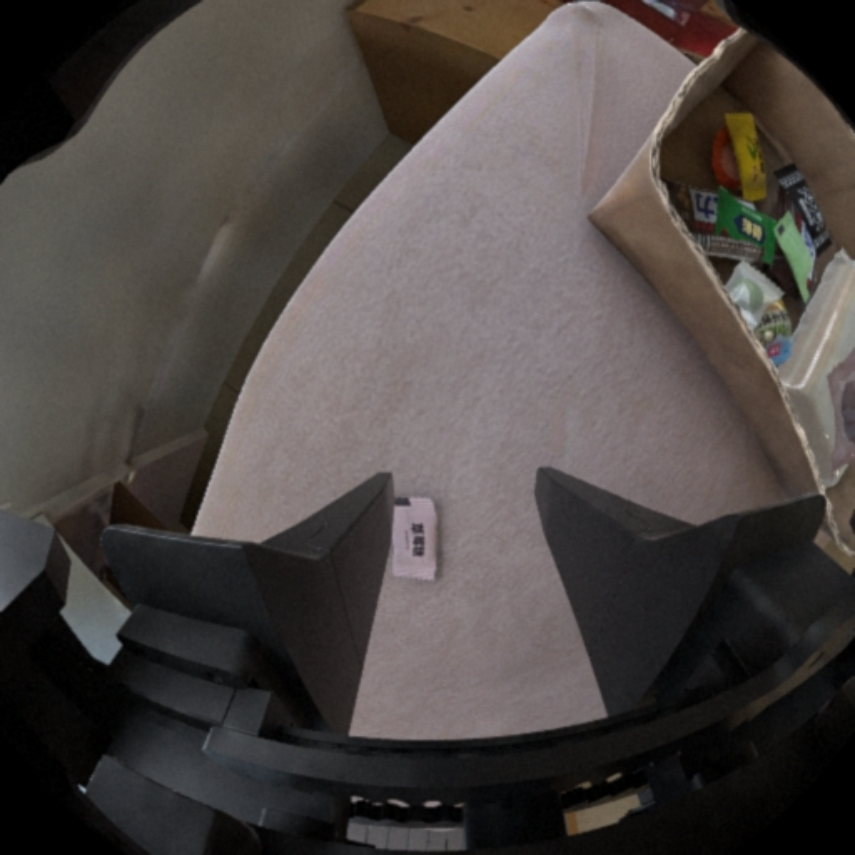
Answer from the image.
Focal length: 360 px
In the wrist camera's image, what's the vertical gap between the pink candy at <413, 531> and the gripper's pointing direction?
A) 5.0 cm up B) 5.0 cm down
B
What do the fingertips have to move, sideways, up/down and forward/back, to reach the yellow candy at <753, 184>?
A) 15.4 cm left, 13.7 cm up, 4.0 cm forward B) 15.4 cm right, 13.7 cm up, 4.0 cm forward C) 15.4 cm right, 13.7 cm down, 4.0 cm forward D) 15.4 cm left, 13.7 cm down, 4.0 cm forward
B
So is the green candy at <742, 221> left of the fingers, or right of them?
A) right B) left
A
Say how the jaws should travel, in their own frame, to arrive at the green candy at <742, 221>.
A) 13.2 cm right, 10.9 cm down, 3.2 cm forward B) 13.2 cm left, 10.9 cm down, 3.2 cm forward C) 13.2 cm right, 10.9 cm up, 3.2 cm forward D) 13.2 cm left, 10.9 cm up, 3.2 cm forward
C
